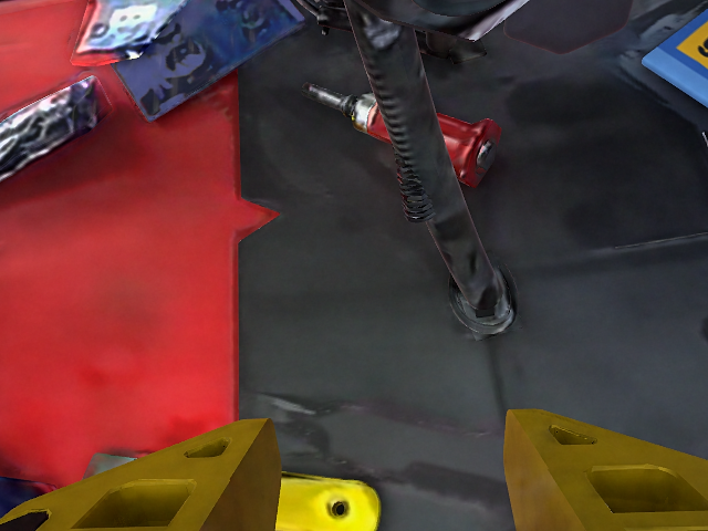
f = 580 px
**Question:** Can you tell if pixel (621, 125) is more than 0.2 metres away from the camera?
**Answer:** Yes.

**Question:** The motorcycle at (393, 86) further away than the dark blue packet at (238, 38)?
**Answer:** No.

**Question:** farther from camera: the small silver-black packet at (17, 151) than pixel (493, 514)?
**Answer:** Yes.

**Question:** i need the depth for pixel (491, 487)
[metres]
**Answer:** Around 0.333 metres.

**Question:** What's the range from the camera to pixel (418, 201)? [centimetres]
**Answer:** Around 29.8 centimetres.

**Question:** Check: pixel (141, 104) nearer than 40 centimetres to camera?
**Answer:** No.

